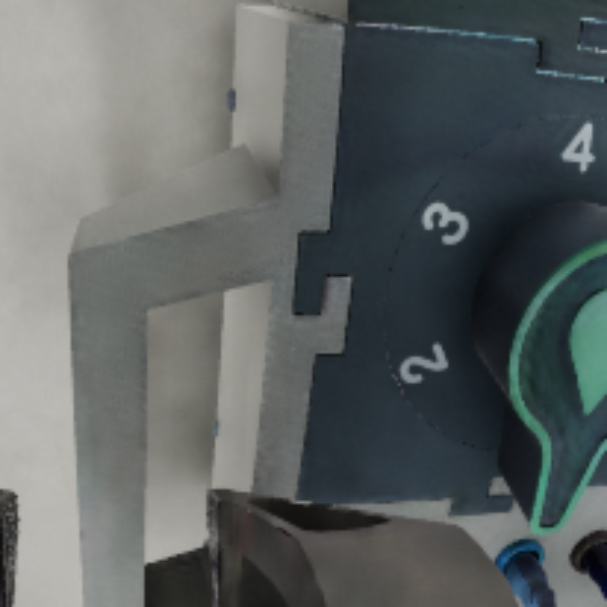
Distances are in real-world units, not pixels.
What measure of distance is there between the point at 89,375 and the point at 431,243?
7.0 centimetres

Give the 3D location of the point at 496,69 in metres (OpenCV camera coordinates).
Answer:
(0.036, -0.041, 0.132)

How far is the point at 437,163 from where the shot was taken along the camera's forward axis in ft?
0.452

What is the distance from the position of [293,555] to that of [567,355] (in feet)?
0.244

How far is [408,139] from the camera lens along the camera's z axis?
135 mm

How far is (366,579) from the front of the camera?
0.076 metres

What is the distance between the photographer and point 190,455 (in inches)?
10.19

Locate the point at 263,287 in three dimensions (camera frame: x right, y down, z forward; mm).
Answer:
(-8, -3, 150)

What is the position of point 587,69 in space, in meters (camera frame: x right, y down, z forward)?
(0.055, -0.043, 0.135)

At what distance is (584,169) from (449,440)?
6.4 cm

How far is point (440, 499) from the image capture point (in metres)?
0.172

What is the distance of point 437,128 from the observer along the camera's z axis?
0.135 metres

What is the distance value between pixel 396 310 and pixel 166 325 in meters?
0.107

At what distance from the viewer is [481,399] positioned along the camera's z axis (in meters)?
0.162

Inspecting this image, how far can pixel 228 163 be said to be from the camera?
16.2cm

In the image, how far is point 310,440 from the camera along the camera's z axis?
158mm
